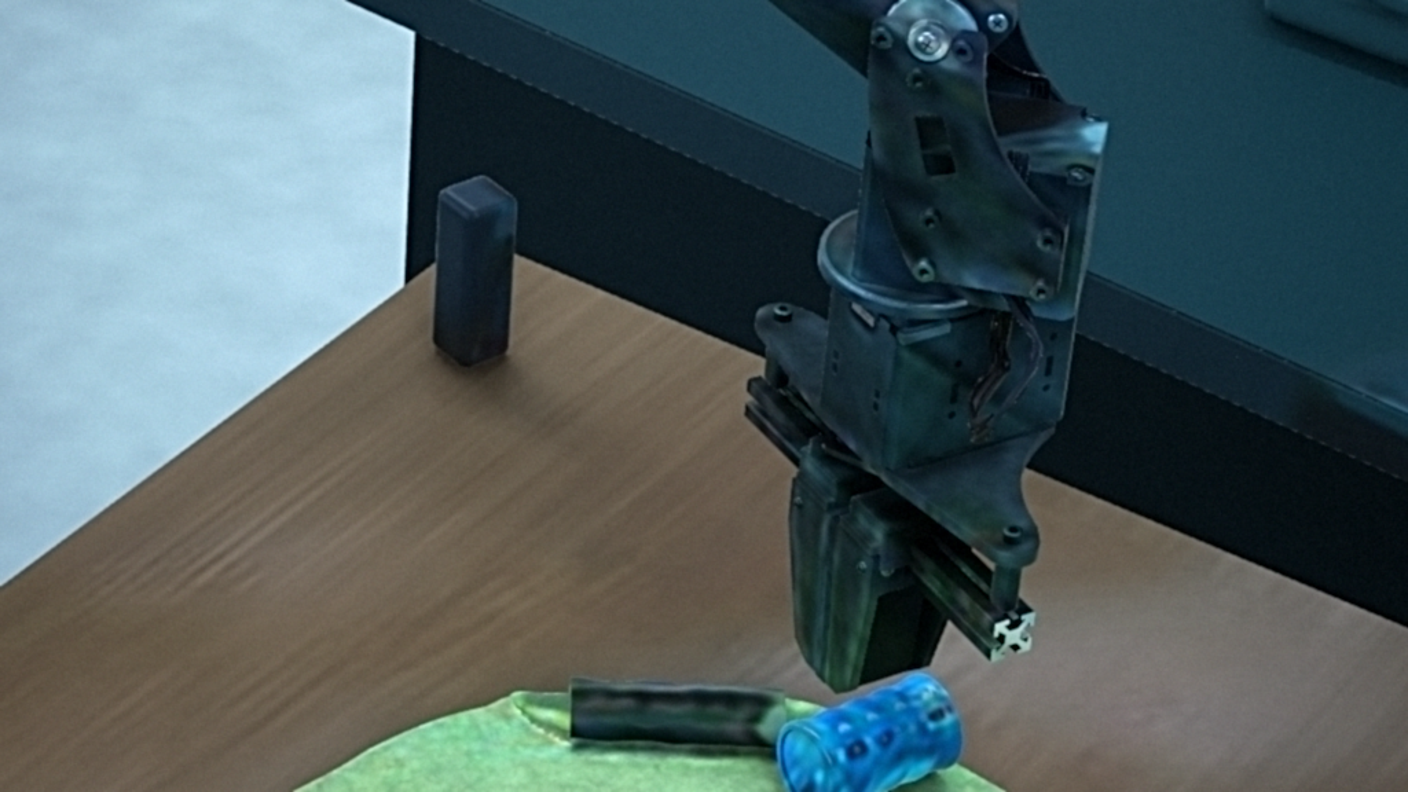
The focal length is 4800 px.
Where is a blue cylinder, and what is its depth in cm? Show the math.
Location: (893, 750)
Edge pixels: (782, 777), (956, 711)
Span in the image = √((956 - 782)² + (777 - 711)²) = 186 px
Physical span ≈ 4.1 cm
Distance = focal length × physical span / span in the image = 4800 × 4.1 / 186 = 105.8 cm
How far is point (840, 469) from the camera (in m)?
1.026
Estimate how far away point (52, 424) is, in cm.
244.6
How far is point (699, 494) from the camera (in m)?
1.160
